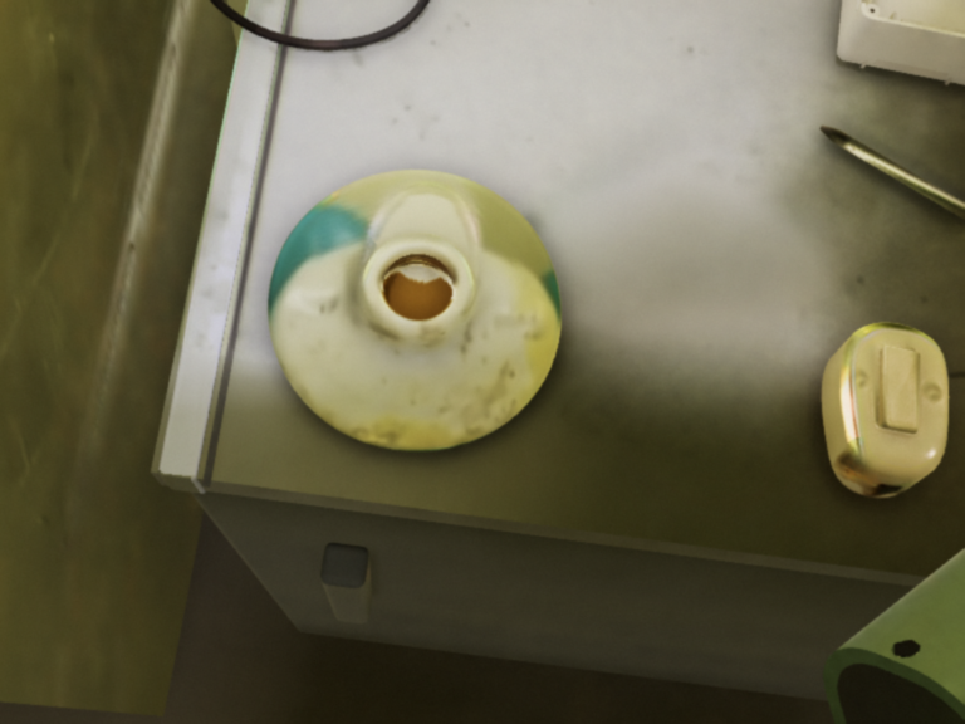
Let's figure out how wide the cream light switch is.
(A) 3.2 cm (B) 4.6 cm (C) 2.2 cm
(B) 4.6 cm
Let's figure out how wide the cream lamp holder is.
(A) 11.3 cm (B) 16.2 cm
(A) 11.3 cm
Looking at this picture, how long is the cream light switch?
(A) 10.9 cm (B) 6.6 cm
(B) 6.6 cm
